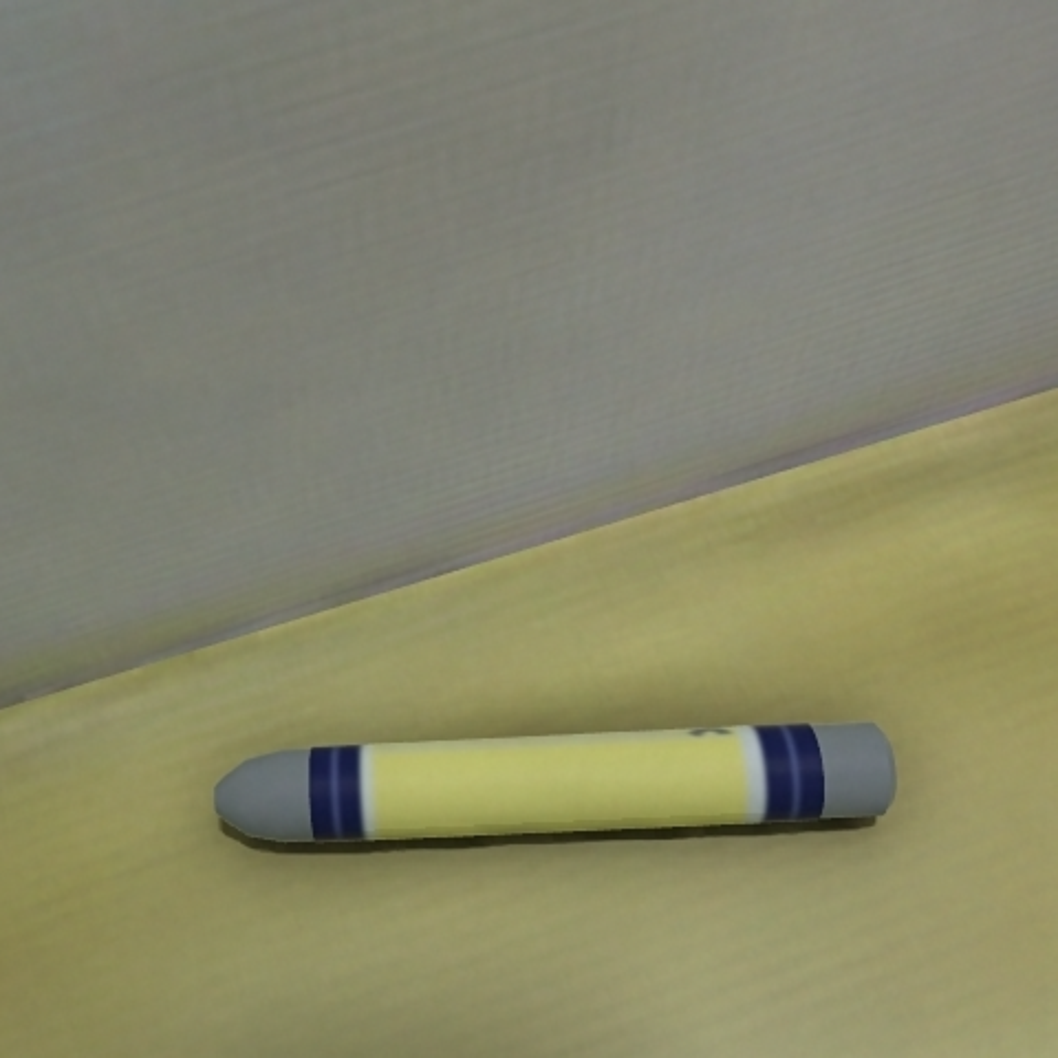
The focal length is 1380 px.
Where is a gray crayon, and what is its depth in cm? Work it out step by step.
Pixel: (825, 757)
Edges: (213, 798), (894, 767)
Apparent size = sqrt((894 - 213)^2 + (798 - 767)^2) = 682 px
Actual size ≈ 7.2 cm
Depth = focal length * actual size / apparent size = 1380 * 7.2 / 682 = 14.6 cm
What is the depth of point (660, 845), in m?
0.151
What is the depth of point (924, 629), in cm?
16.2
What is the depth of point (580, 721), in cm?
16.0
